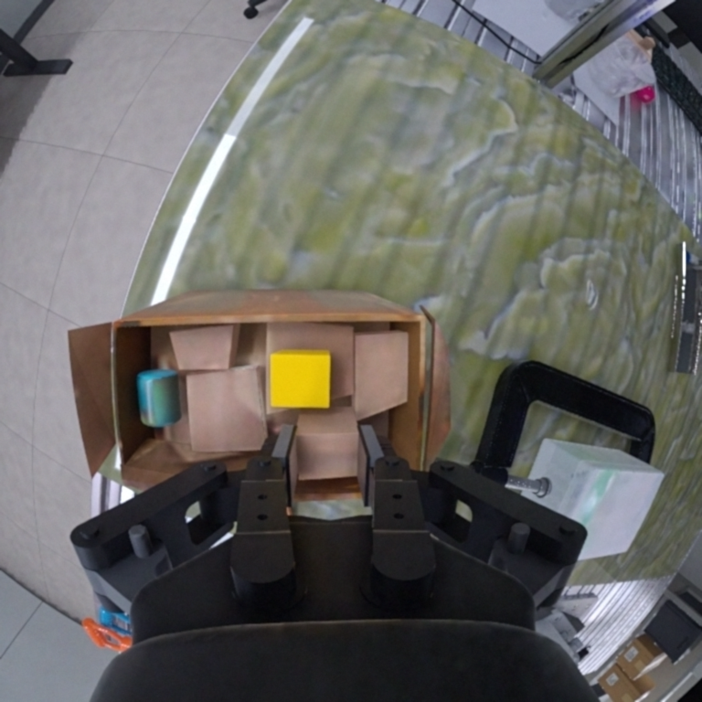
> What's the left-right, up-down, front-back correction to get the jaws on the wooden block located at (207, 355)? In cm, please.
left: 6.2 cm, then up: 4.0 cm, then forward: 2.8 cm
> how far in front of the tool tip is the cardboard box located at (151, 460), along the approach
In cm, please.
about 1.8 cm
> Looking at the gripper, is the cardboard box located at (151, 460) off to its left or its right?
left
> Up-down offset from the TCP line to the cardboard box located at (151, 460), per the wrist camera? In cm, please.
down: 1.8 cm
